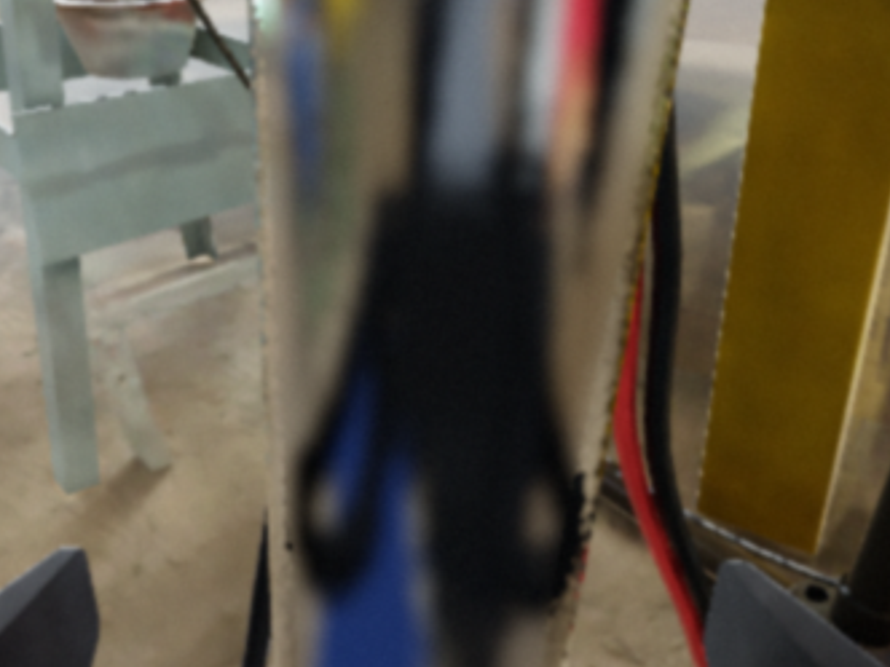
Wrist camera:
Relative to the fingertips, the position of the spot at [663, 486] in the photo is higher.
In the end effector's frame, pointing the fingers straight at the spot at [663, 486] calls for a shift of 6.7 cm right and 6.9 cm down.
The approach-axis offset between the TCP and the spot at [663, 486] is 10.2 cm.
